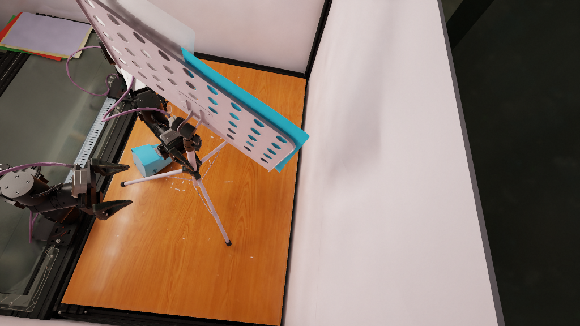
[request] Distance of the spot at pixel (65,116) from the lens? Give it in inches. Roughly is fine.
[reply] 47 inches
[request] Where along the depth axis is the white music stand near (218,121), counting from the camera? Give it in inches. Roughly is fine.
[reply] 22 inches
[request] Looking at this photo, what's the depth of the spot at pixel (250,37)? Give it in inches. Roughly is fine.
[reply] 55 inches
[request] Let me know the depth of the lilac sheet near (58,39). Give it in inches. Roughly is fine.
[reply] 52 inches
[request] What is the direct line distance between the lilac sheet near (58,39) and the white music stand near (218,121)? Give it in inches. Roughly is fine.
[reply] 51 inches
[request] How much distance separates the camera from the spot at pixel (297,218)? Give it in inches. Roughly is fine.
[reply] 44 inches
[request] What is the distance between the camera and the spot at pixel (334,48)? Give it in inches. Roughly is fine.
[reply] 36 inches
